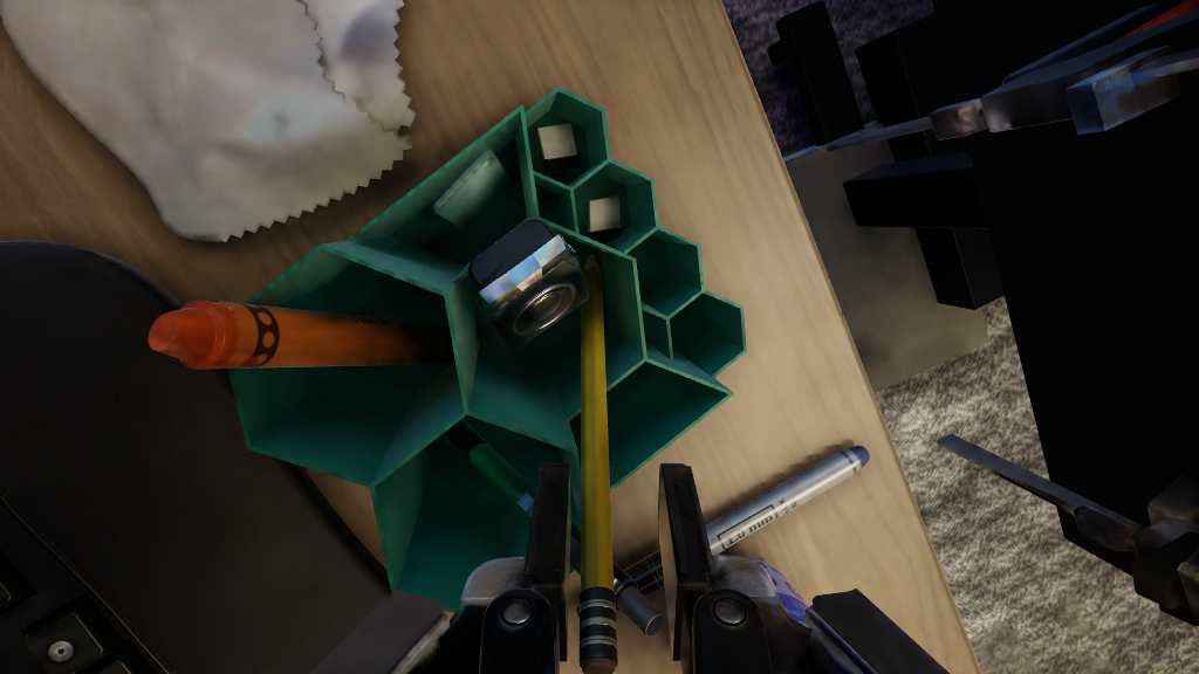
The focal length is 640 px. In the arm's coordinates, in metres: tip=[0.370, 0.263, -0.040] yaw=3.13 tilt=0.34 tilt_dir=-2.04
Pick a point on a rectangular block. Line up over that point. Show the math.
Rectangular block: at (458, 205)
Spot straight below the gripper: (609, 478)
Offset right in the picture ≈ -0.038 m
Offset up in the picture ≈ 0.069 m
Picture right, in the arm's axes = (cos(yaw), sin(yaw)) = (cos(3.13), sin(3.13)) = (-1.000, 0.012)
Picture up, in the arm's axes = (-sin(yaw), cos(yaw)) = (-0.012, -1.000)
Move = offset right · picture right + offset up · picture up = -0.038 · (-1.000, 0.012) + 0.069 · (-0.012, -1.000) = (0.037, -0.069) m
New position = tip + move = (0.370, 0.263) + (0.037, -0.069) = (0.407, 0.194) m
Distance to move = √(0.037² + (-0.069)²) = 0.078 m
Lined up before moving (within 0.02 m)? 0.078 ≥ 0.02, so no
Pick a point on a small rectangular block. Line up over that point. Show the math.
Small rectangular block: at (609, 217)
Spot straight below the gripper: (609, 478)
Offset right in the picture ≈ 0.014 m
Offset up in the picture ≈ 0.065 m
Picture right, in the arm's axes = (cos(yaw), sin(yaw)) = (cos(3.13), sin(3.13)) = (-1.000, 0.012)
Picture up, in the arm's axes = (-sin(yaw), cos(yaw)) = (-0.012, -1.000)
Move = offset right · picture right + offset up · picture up = 0.014 · (-1.000, 0.012) + 0.065 · (-0.012, -1.000) = (-0.015, -0.065) m
New position = tip + move = (0.370, 0.263) + (-0.015, -0.065) = (0.355, 0.198) m
Distance to move = √((-0.015)² + (-0.065)²) = 0.067 m
Lined up before moving (within 0.02 m)? 0.067 ≥ 0.02, so no
